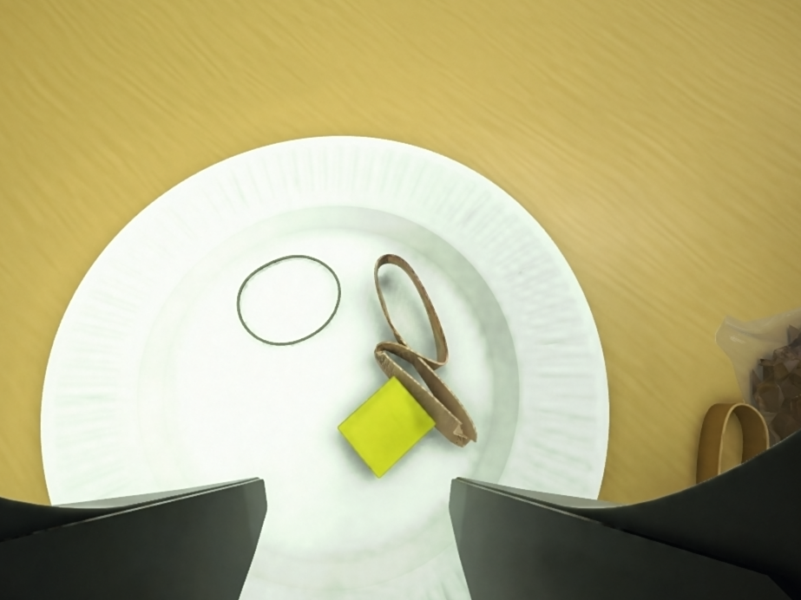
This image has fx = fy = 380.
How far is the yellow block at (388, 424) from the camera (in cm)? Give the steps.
Actual size ~ 3.2 cm
Endpoints: (357, 453), (415, 400)
Size in pixels = sqrt((415 - 357)**2 + (453 - 400)**2) = 79 px
Distance = focal length * actual size / size in pixels = 380 * 3.2 / 79 = 15.4 cm
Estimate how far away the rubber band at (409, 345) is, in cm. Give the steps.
Actual size ~ 7.9 cm
Endpoints: (380, 257), (437, 430)
Size in pixels = sqrt((437 - 380)**2 + (430 - 257)**2) = 182 px
Distance = focal length * actual size / size in pixels = 380 * 7.9 / 182 = 16.5 cm
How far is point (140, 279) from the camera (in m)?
0.171
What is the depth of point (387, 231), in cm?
18.8
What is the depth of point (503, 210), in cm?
17.3
